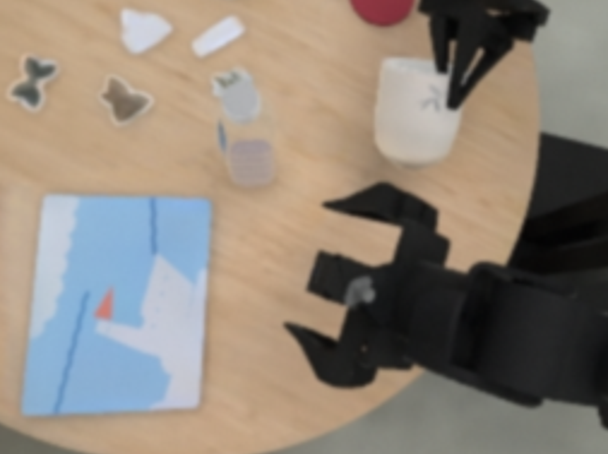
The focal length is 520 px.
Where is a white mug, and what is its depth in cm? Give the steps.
Position in the image: (412, 87)
Endpoints: (375, 108), (459, 120)
Size in the image = √((459 - 375)² + (120 - 108)²) = 85 px
Actual size ≈ 8.2 cm
Distance = focal length · actual size / size in the image = 520 · 8.2 / 85 = 50.2 cm
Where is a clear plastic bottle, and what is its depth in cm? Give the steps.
Position in the image: (248, 150)
Endpoints: (216, 140), (275, 140)
Size in the image = 275 - 216 = 59 px
Actual size ≈ 5.5 cm
Distance = focal length · actual size / size in the image = 520 · 5.5 / 59 = 48.5 cm
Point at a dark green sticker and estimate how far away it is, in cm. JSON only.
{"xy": [34, 70], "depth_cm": 64.2}
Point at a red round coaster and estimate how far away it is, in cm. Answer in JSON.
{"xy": [380, 1], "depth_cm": 69.9}
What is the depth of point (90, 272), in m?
0.616
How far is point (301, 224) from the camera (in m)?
0.656
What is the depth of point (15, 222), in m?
0.620
